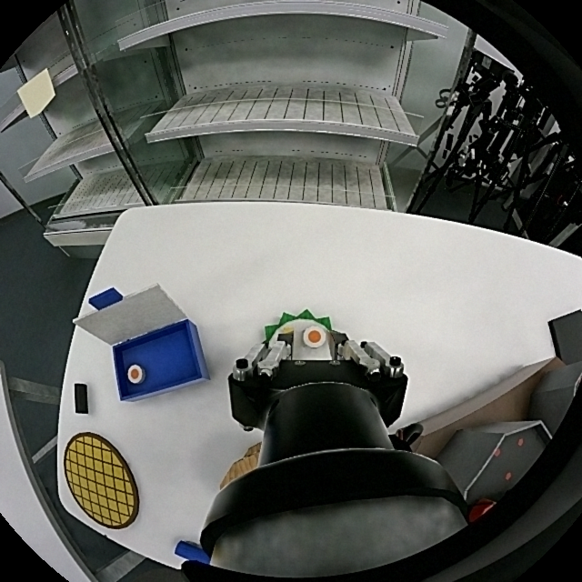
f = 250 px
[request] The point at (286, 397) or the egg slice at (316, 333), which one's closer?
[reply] The point at (286, 397).
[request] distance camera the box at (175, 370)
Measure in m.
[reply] 0.284 metres.
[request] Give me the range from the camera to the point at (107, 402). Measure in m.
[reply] 0.273 metres.
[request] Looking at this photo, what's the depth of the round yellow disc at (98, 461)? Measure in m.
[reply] 0.229 metres.
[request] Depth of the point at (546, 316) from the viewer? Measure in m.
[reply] 0.304 metres.
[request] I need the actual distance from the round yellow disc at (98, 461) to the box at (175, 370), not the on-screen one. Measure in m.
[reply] 0.205 metres.
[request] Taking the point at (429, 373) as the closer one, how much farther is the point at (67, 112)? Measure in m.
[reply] 0.451 metres.
